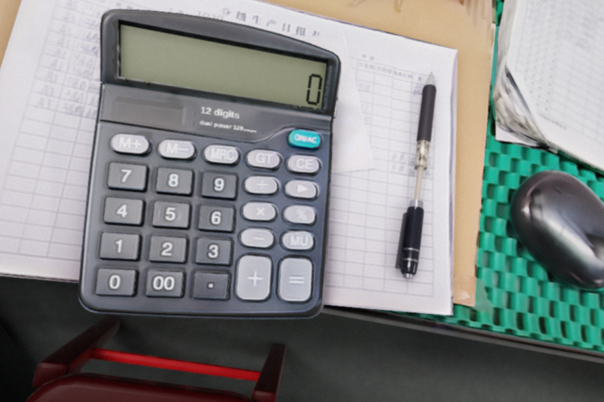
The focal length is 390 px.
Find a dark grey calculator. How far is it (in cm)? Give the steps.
Pixel: (199, 196)
Opposite edges: (199, 318), (221, 19)
Size in pixels = sqrt((221 - 199)^2 + (318 - 19)^2) = 300 px
Physical size ≈ 15.1 cm
Depth = focal length * physical size / size in pixels = 390 * 15.1 / 300 = 19.6 cm
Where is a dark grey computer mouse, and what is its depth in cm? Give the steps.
Pixel: (574, 251)
Opposite edges: (537, 262), (600, 199)
Size in pixels = sqrt((600 - 537)^2 + (262 - 199)^2) = 89 px
Physical size ≈ 6.3 cm
Depth = focal length * physical size / size in pixels = 390 * 6.3 / 89 = 27.6 cm
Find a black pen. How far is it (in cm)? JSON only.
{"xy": [414, 212], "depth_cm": 24.3}
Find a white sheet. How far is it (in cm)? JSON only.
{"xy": [518, 141], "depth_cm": 30.4}
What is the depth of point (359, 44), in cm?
27.1
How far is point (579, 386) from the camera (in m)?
1.153
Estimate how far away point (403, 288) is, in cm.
24.0
